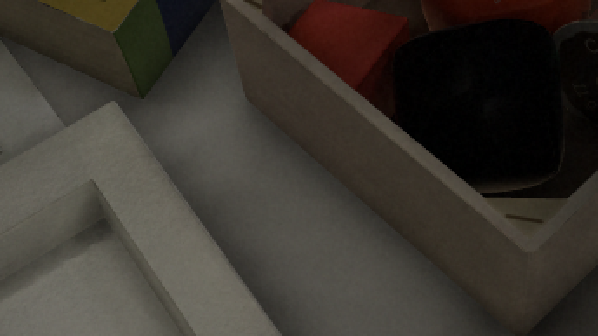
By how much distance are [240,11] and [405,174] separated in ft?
0.239

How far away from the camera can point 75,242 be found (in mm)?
385

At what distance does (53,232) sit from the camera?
38.0 cm

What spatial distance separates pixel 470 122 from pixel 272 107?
0.276 feet

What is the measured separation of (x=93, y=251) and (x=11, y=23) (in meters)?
0.098

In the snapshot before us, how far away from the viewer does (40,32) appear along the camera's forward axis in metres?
0.418

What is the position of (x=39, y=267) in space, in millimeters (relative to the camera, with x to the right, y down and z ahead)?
(-84, 32, 382)

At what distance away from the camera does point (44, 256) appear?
1.259ft

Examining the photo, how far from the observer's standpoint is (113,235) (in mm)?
385

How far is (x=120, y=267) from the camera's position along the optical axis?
379 mm

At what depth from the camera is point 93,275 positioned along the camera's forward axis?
14.89 inches

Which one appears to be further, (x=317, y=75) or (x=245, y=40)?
(x=245, y=40)

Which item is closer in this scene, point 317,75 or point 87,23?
point 317,75

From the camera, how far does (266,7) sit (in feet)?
1.211

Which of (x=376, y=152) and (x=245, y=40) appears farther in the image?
(x=245, y=40)

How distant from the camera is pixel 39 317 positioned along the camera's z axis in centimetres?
37.3

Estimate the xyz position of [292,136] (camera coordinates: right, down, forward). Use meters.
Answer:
(-0.002, -0.011, 0.402)

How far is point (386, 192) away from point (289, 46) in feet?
0.182

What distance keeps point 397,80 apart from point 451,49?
0.022 meters

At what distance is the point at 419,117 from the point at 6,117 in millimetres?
157

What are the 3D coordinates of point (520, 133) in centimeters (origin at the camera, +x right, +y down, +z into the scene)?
(6.5, -1.0, 34.1)
